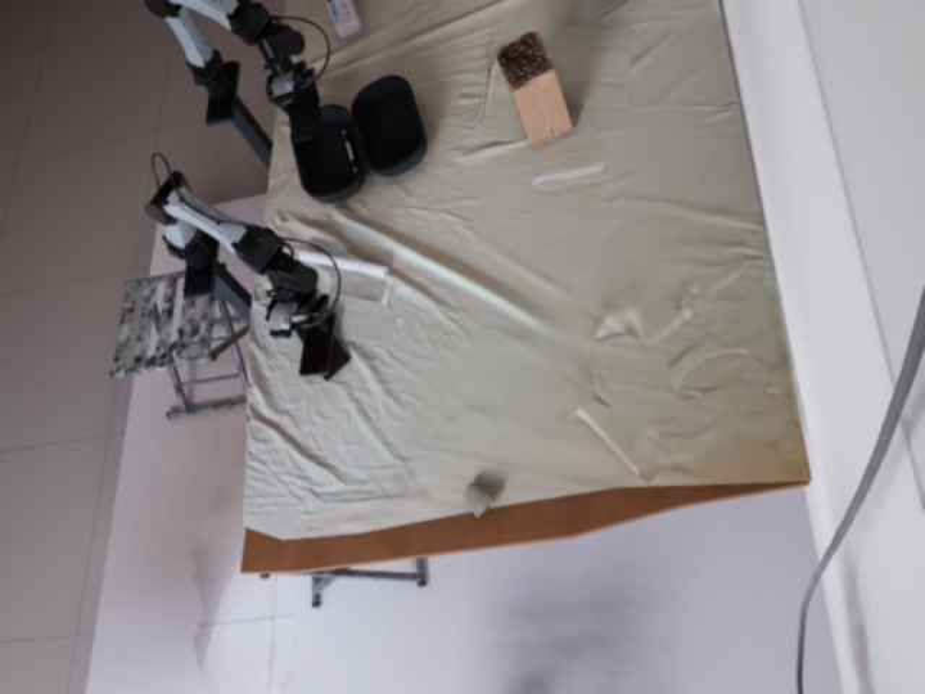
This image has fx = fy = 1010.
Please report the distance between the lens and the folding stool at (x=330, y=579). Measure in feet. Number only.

8.3

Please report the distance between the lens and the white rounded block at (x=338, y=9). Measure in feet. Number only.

9.2

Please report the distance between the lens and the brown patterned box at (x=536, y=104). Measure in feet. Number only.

7.6

